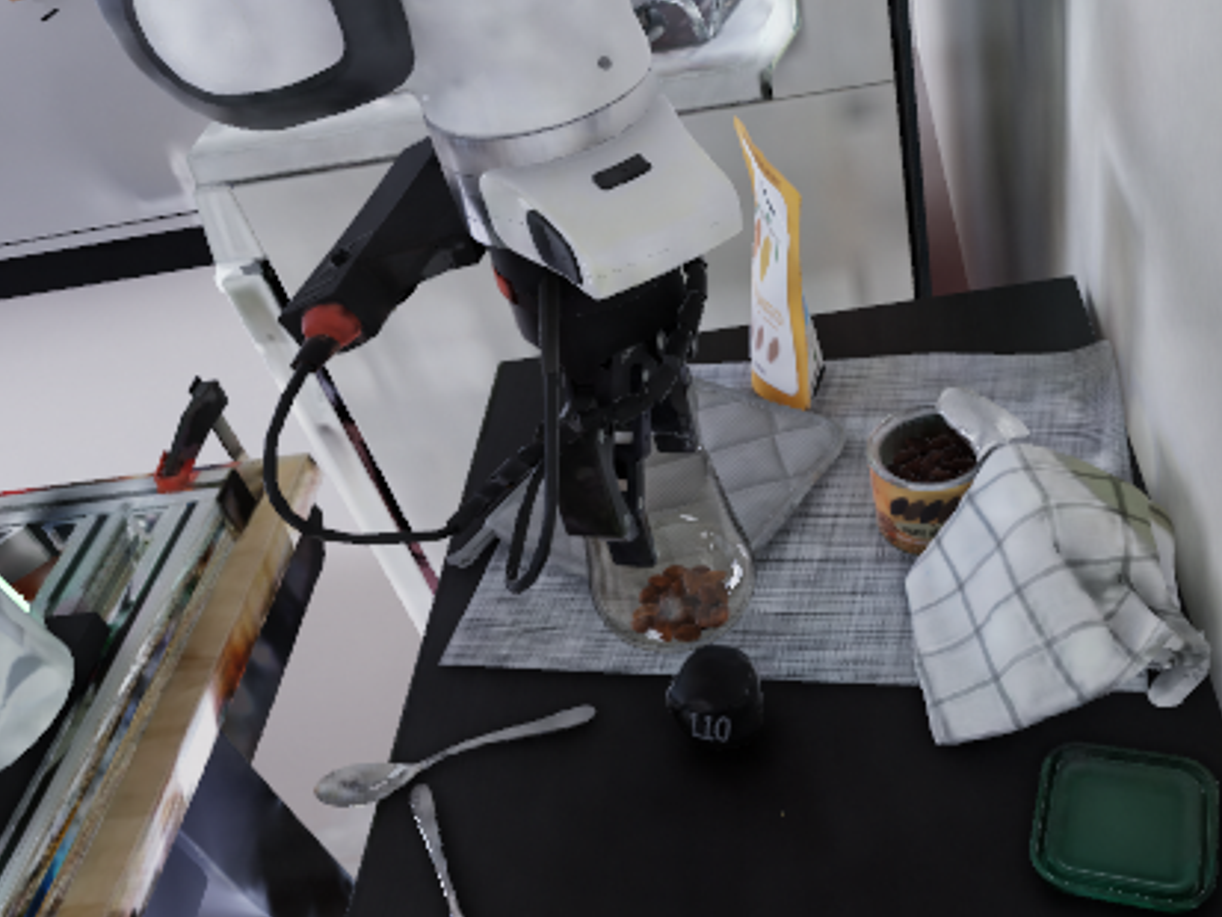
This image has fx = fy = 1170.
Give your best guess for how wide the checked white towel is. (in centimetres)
That'd be about 15.7 cm.
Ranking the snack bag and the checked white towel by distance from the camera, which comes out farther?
The more distant is the snack bag.
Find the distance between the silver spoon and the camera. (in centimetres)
About 72.5 cm.
